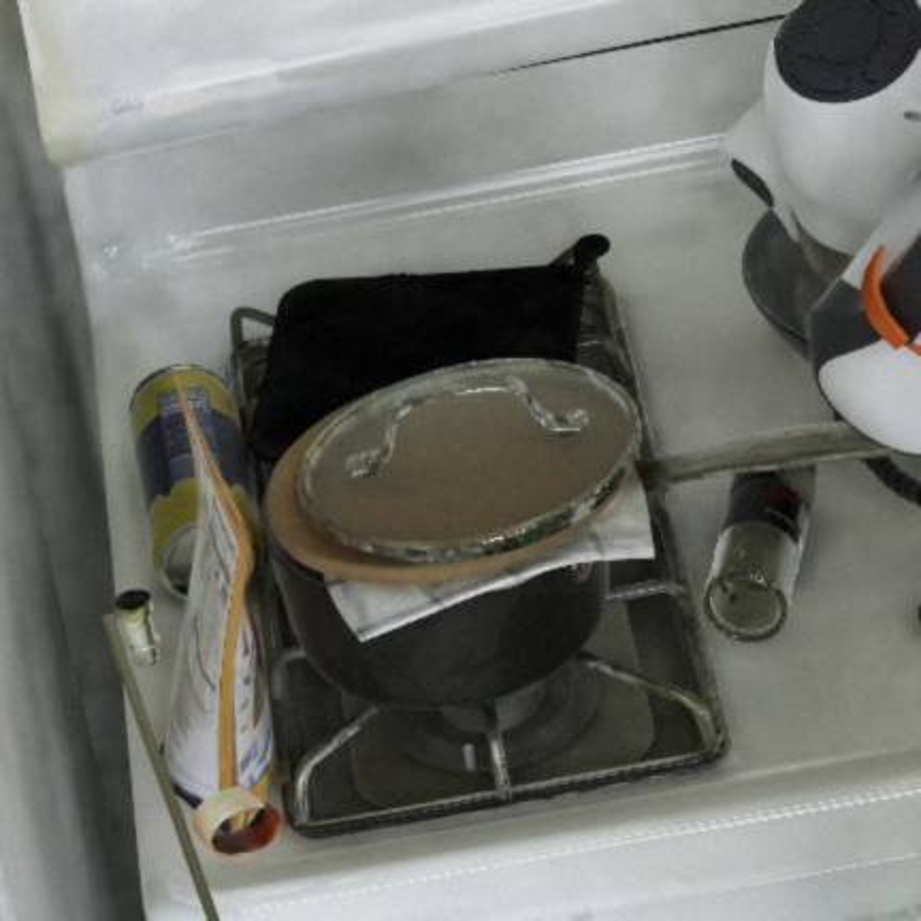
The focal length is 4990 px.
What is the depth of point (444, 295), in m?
2.726
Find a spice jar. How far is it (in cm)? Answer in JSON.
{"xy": [762, 502], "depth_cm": 252.0}
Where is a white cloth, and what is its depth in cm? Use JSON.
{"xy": [602, 542], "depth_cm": 237.4}
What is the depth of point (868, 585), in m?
2.521
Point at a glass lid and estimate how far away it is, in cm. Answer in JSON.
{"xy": [476, 461], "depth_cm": 239.9}
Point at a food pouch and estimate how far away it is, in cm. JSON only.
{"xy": [220, 715], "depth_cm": 239.9}
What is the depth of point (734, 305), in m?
2.744
